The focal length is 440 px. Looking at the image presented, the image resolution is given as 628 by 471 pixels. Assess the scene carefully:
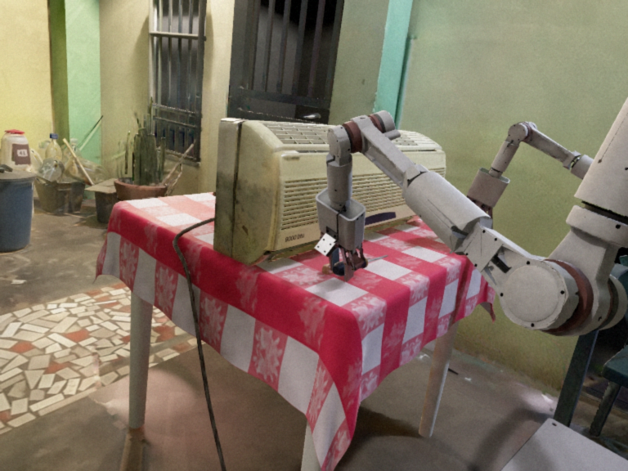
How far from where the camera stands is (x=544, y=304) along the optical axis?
392mm

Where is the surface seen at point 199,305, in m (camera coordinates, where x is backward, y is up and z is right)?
(-1.007, -0.160, -0.261)

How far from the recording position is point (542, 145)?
1.153m

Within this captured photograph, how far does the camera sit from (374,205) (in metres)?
1.115

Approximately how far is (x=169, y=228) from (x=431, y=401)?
3.518 ft

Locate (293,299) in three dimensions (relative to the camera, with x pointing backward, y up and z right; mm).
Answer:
(-833, -121, -39)

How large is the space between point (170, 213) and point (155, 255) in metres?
0.156

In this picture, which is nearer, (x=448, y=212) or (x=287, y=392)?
(x=448, y=212)

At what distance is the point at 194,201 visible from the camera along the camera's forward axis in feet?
4.469

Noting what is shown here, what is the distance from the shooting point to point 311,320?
0.808 m

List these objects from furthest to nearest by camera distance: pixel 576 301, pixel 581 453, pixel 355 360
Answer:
1. pixel 581 453
2. pixel 355 360
3. pixel 576 301

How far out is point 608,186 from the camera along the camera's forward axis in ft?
1.271

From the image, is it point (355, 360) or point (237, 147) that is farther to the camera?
point (237, 147)

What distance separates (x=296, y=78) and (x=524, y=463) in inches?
83.44

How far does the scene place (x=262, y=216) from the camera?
2.815 ft

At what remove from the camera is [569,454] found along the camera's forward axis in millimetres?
1031

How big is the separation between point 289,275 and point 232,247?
0.457 feet
